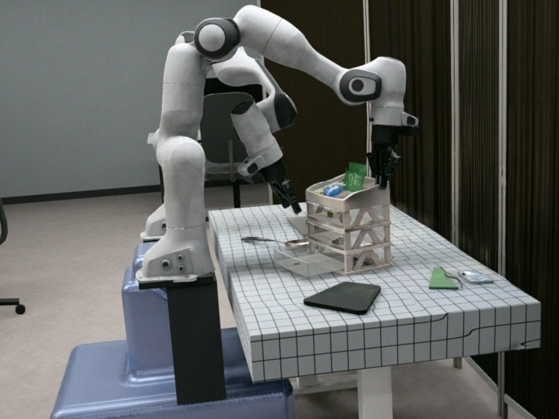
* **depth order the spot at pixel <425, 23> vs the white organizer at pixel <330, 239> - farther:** spot at pixel <425, 23>
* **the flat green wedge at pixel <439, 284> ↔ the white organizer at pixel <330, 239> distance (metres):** 0.33
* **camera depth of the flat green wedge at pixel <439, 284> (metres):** 1.81
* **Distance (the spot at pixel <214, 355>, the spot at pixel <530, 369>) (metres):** 1.11
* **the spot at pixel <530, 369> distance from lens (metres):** 2.42
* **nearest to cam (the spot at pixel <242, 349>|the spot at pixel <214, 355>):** spot at pixel <214, 355>
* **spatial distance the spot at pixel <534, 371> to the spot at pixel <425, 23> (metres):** 1.40
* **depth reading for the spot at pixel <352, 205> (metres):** 1.92
